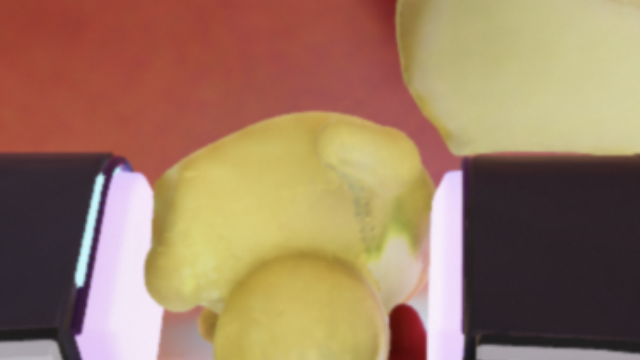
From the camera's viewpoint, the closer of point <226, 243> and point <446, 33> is point <226, 243>.
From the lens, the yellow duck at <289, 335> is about 12 cm away.
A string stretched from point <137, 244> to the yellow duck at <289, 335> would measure 2 cm.
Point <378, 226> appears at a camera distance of 13 cm.
